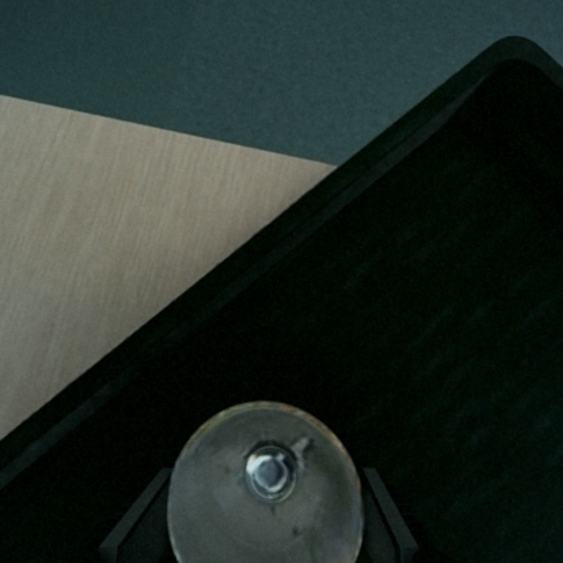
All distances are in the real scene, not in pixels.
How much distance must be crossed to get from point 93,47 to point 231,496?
194.3 centimetres

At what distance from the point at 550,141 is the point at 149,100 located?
5.132 feet

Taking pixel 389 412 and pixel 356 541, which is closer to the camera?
pixel 356 541

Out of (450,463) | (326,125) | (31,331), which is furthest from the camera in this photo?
(326,125)

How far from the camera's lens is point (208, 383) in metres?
0.132

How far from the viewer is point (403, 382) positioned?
0.128 m

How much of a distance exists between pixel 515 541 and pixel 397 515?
0.107 meters

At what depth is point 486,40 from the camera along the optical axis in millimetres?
1187

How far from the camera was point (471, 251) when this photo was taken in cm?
13.5

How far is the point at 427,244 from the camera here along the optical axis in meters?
0.137

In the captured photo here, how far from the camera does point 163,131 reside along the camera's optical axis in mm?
160

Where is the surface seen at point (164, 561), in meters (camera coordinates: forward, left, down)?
(0.122, 0.058, 0.139)

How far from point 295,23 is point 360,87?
478mm

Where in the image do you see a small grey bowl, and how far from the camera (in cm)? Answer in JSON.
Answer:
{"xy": [290, 493], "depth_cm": 11.2}

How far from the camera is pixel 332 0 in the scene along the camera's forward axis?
4.094 feet

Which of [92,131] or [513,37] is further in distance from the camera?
[92,131]

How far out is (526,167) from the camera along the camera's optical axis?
0.127 metres

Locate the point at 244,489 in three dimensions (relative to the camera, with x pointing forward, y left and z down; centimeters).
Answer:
(11.2, 1.7, 9.6)
